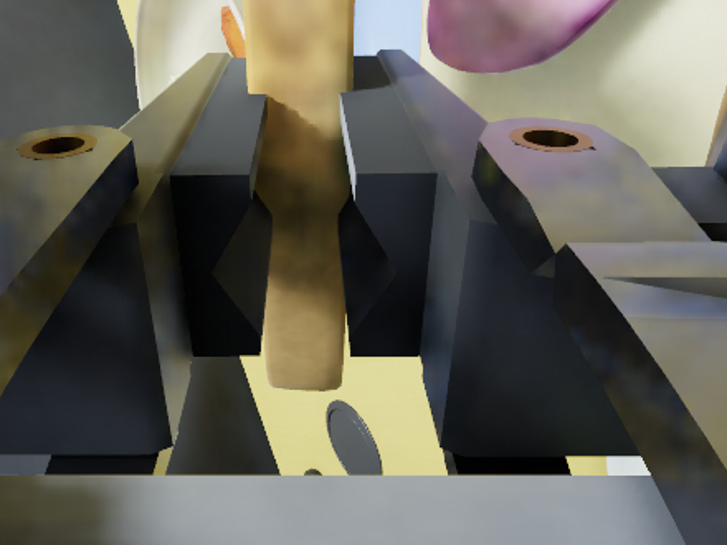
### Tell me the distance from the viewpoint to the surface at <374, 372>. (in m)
0.34

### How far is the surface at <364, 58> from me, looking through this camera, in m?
0.10

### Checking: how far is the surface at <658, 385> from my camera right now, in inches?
1

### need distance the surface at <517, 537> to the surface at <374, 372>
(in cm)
32

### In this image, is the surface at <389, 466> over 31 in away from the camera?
No.

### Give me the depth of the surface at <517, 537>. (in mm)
24

